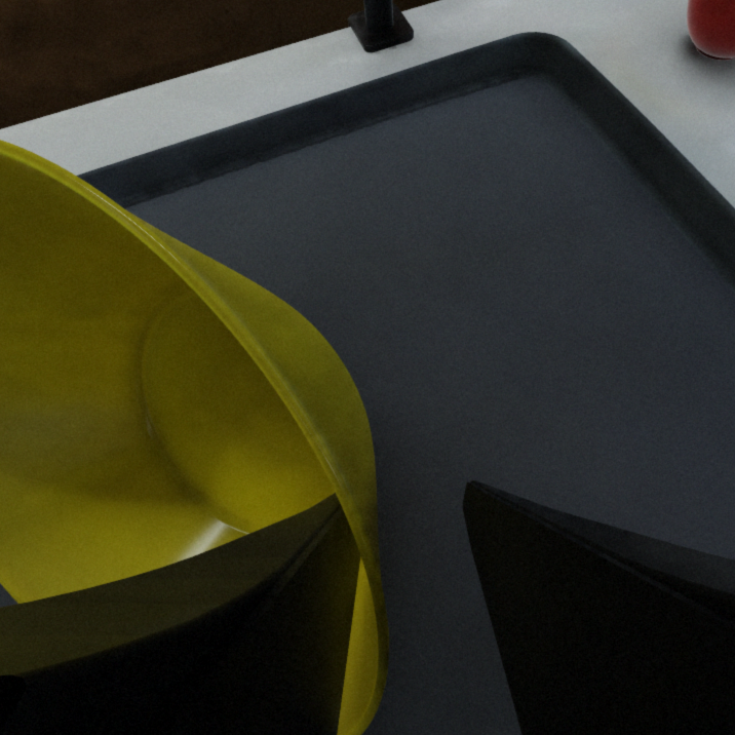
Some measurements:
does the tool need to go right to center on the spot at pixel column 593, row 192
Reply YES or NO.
YES.
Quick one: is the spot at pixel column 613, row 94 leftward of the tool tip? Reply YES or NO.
NO.
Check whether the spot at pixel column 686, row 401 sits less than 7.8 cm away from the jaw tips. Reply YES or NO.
NO.
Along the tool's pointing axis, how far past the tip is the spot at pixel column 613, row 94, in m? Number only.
0.228
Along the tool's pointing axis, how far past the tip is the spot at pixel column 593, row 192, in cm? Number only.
19.3
